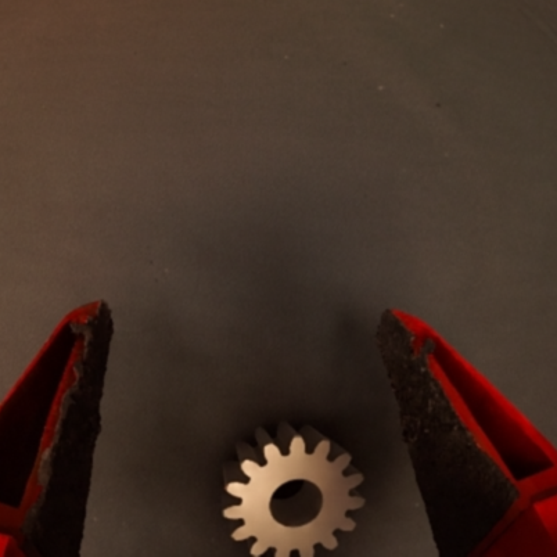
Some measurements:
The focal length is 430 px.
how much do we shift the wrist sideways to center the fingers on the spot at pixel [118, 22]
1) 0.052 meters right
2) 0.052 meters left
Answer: 2
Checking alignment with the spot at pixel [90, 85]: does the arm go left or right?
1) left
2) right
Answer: 1
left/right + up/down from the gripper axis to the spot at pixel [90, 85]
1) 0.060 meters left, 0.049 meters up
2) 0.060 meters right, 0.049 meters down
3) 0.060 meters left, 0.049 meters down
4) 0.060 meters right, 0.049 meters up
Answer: 1
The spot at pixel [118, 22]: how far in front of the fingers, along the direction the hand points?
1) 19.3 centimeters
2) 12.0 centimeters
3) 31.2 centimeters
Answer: 2
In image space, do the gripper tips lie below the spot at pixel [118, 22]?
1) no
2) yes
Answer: 2
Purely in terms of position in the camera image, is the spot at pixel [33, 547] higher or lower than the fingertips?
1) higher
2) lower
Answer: 2
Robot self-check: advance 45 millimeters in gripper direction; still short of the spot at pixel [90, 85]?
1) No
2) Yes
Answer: 2
